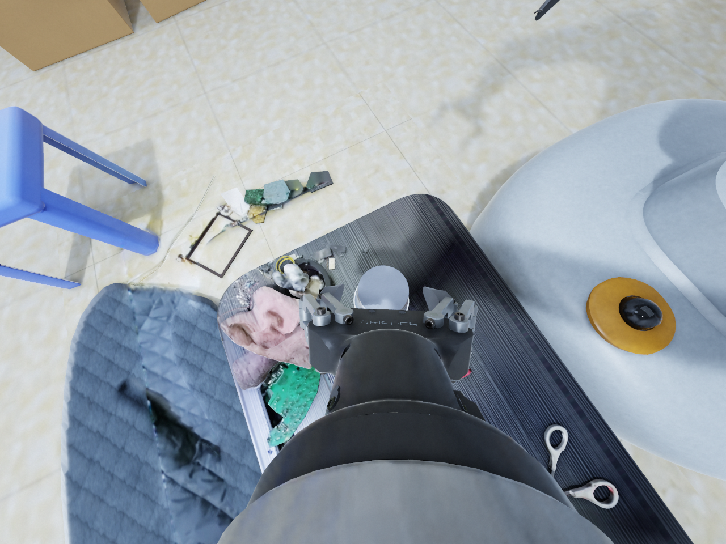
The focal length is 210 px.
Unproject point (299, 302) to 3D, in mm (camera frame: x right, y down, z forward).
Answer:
(-47, 23, 159)

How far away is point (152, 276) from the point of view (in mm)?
620

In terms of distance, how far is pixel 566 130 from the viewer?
0.672 metres

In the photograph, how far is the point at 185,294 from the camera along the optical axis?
1.878 ft

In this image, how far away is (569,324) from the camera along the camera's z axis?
0.293 metres

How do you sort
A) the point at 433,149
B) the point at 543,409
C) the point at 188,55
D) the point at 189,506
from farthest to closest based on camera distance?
the point at 188,55 → the point at 433,149 → the point at 189,506 → the point at 543,409

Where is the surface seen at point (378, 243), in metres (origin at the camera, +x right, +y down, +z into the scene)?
(0.023, -0.043, 0.327)

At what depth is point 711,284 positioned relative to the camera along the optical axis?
25.1 cm

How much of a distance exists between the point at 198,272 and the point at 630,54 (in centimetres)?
160.7

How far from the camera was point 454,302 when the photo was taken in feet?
0.515

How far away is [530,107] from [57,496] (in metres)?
1.664

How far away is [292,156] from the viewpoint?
2.312ft

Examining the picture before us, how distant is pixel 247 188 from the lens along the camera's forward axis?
68.1cm

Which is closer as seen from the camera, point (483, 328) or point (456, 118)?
point (483, 328)

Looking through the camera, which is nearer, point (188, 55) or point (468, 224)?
point (468, 224)

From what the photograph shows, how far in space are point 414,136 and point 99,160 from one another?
3.017ft

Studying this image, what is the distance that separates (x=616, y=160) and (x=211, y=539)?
99.2cm
